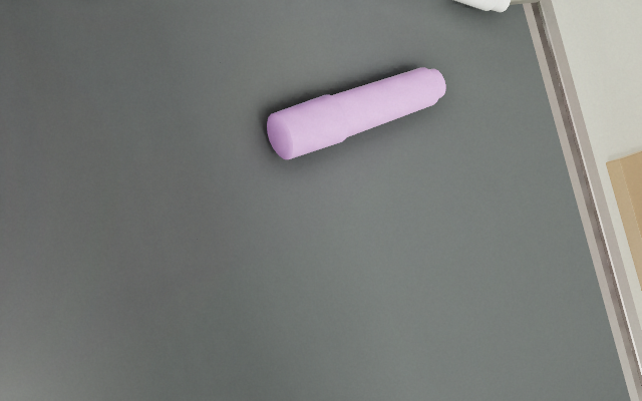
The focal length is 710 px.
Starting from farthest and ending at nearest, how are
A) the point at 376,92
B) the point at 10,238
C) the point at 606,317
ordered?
1. the point at 606,317
2. the point at 376,92
3. the point at 10,238

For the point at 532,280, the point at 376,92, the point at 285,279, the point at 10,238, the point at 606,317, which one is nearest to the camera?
the point at 10,238

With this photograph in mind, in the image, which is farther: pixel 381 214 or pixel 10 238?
pixel 381 214

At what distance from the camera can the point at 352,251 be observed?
0.261 meters

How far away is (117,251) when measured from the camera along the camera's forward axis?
8.29 inches

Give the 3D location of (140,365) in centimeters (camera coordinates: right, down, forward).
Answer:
(-5.3, 4.9, 20.9)

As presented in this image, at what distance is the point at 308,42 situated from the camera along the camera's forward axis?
0.870 ft

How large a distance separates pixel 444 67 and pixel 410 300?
0.103 meters

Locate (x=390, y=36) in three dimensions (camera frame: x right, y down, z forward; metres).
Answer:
(0.029, -0.067, 0.291)

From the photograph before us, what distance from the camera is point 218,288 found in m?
0.227

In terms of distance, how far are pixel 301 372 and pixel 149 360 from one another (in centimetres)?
5.4

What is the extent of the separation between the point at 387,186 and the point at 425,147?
28 mm

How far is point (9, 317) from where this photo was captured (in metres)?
0.191

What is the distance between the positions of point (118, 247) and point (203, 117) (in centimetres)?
5.2

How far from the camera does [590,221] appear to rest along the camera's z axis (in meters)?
0.365

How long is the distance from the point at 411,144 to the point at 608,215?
0.450 ft

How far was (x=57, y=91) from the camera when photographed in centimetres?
20.8

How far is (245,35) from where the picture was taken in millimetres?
249

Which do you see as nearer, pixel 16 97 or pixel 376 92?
pixel 16 97

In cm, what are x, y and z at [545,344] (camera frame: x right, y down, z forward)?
(9.9, 6.4, 31.5)

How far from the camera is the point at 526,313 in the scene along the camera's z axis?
311 mm

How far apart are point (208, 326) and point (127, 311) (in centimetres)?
2.6

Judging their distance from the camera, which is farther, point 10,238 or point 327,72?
point 327,72
